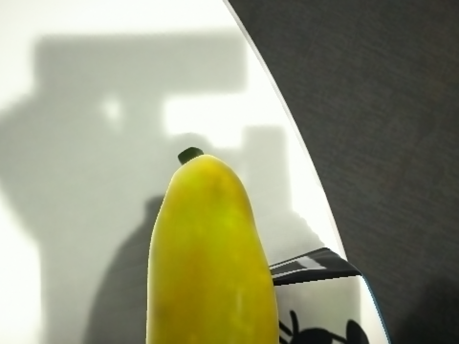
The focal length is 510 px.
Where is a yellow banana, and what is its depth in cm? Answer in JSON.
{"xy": [232, 290], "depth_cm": 13.7}
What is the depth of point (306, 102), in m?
0.988
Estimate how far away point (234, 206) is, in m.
0.156
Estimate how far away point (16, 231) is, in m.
0.255
